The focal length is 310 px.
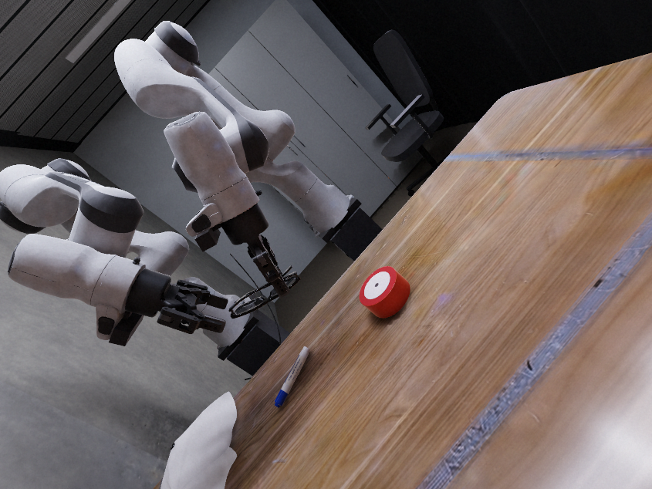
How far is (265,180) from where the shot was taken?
932mm

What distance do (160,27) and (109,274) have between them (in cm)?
59.3

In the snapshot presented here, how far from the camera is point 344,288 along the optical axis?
0.72m

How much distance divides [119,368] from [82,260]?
3.267ft

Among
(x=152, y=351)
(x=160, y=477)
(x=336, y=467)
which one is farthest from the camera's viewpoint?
(x=152, y=351)

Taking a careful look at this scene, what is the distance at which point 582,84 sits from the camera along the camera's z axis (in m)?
0.56

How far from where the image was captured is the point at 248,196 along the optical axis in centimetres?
50.8

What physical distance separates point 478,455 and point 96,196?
0.65 meters

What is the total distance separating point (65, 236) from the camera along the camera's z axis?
162.8 cm

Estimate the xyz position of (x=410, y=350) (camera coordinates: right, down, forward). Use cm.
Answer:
(12.1, 15.1, 46.7)

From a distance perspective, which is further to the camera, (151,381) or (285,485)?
(151,381)

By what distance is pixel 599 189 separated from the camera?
407 millimetres

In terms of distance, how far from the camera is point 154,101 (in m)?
0.60

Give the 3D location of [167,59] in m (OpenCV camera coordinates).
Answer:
(-0.383, -0.449, 0.697)

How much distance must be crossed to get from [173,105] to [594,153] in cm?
74.2

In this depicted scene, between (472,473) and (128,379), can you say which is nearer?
(472,473)

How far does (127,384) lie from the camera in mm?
1202
